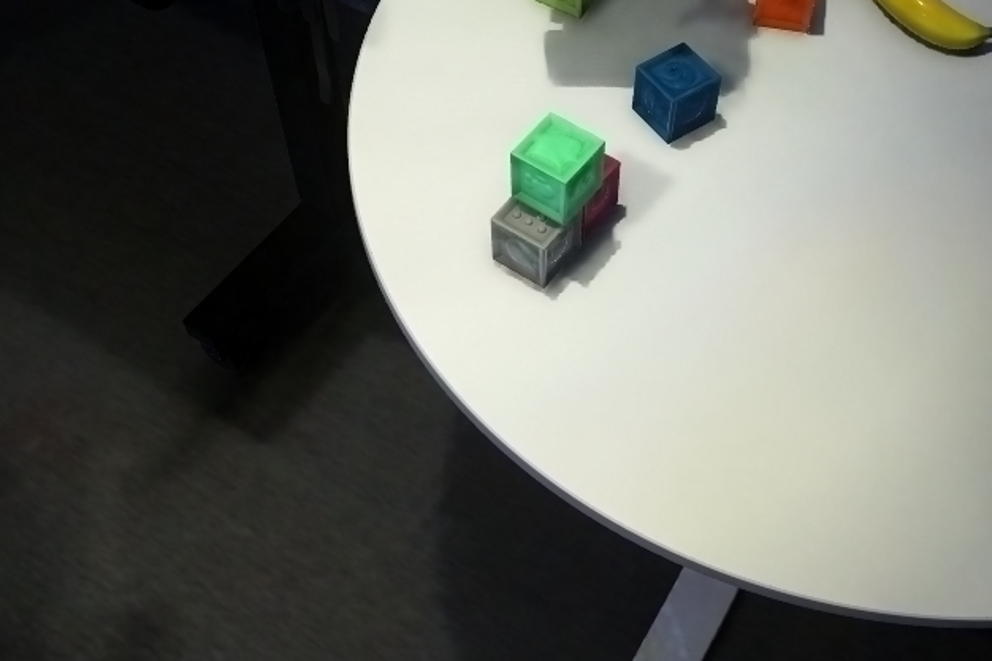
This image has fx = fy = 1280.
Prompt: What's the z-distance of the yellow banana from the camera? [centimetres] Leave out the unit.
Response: 120.8

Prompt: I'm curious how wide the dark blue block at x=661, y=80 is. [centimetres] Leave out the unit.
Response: 8.3

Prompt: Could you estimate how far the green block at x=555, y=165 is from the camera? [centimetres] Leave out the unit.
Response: 99.3

